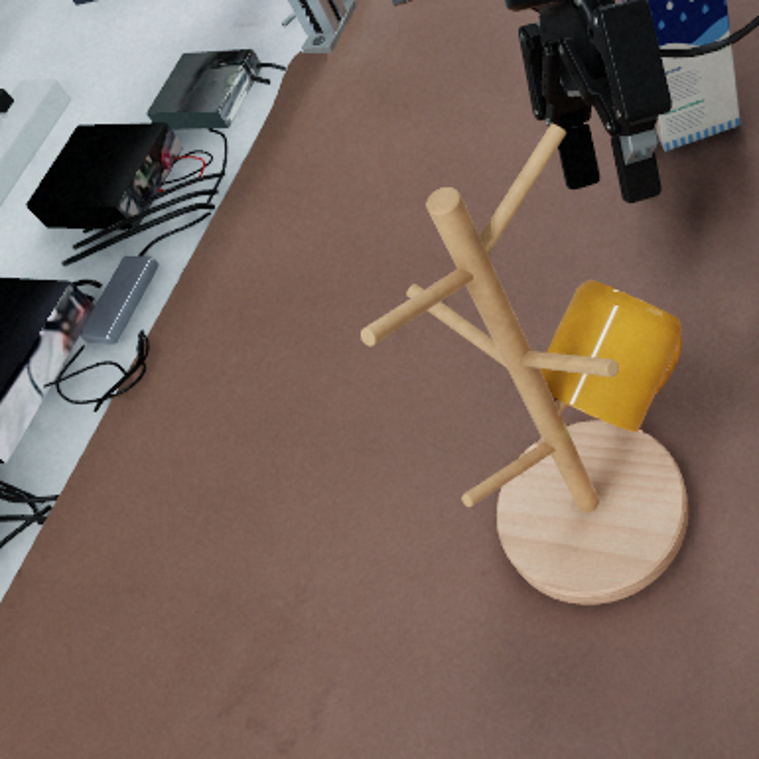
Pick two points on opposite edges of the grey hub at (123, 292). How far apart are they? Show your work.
Real size ≈ 10.3 cm
Endpoints: (95, 342), (144, 256)
Size in the image = √((144 - 95)² + (342 - 256)²) = 99 px
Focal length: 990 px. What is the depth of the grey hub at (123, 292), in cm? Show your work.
Distance = focal length · real size / size in the image = 990 · 10.3 / 99 = 103.0 cm
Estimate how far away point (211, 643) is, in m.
0.743
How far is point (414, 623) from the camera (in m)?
0.704
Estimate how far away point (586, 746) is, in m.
0.623
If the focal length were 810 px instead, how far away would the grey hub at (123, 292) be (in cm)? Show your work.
Distance = focal length · real size / size in the image = 810 · 10.3 / 99 = 84.3 cm
